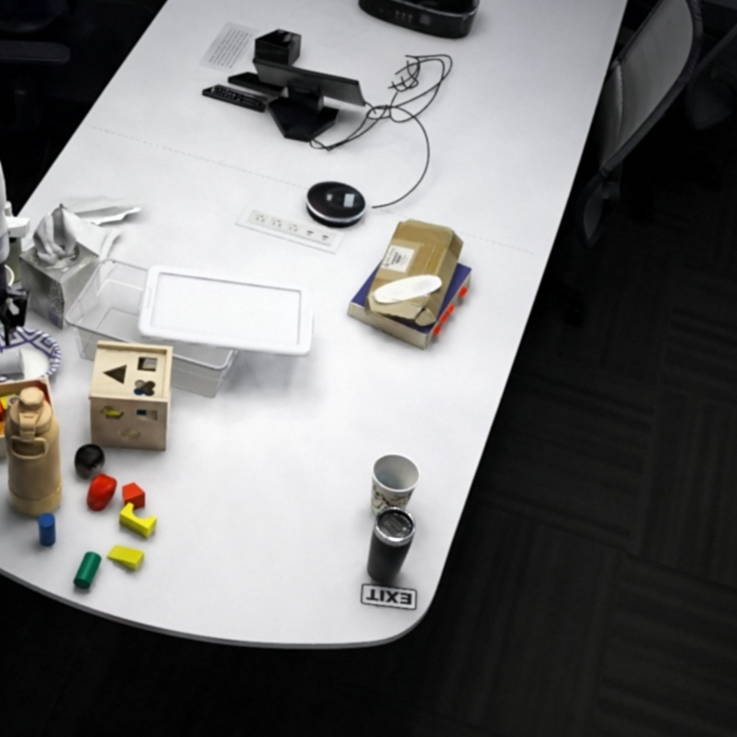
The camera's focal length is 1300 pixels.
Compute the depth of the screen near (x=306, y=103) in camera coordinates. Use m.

3.16

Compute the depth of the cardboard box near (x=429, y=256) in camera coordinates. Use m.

2.78

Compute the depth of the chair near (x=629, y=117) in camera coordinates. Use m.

3.44

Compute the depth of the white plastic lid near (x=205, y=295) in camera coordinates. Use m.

2.57

